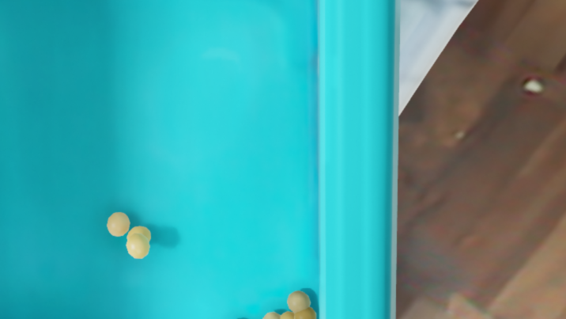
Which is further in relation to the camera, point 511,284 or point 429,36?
point 511,284

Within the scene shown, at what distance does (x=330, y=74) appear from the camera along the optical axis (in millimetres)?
95

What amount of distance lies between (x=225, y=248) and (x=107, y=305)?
37 millimetres

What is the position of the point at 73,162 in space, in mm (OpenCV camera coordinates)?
(-54, 1, 209)

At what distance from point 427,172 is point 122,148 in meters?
0.788

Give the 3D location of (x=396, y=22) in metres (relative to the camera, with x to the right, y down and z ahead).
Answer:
(0.014, -0.017, 0.096)

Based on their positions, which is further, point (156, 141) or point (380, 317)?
point (156, 141)

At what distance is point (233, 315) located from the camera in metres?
0.211

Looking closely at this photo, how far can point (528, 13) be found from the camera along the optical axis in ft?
2.995

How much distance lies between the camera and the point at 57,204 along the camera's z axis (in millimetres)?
212

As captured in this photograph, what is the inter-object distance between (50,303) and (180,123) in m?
0.062

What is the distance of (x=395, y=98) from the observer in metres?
0.099

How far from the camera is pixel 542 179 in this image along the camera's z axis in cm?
94.6

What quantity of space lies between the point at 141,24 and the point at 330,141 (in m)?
0.115

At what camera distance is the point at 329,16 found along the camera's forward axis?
0.308 ft

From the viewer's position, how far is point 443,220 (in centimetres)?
97.2

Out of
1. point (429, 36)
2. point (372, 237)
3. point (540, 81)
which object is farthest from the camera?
point (540, 81)

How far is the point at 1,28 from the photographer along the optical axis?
20.5 centimetres

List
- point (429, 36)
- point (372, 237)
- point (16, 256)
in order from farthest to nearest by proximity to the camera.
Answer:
point (16, 256) → point (429, 36) → point (372, 237)

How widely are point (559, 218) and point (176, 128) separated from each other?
2.735 ft

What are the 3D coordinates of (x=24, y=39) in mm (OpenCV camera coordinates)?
(-66, -30, 205)

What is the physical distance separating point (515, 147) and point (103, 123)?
31.69 inches

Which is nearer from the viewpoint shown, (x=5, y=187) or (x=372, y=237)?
(x=372, y=237)
